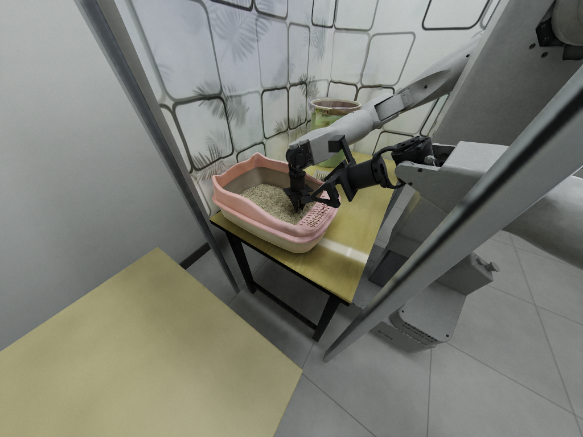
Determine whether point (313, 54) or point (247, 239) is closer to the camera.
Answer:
point (247, 239)
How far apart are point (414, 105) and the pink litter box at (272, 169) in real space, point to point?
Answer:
0.605 meters
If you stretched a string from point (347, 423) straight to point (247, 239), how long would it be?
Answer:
1.006 meters
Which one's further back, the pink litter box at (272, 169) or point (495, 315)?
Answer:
point (495, 315)
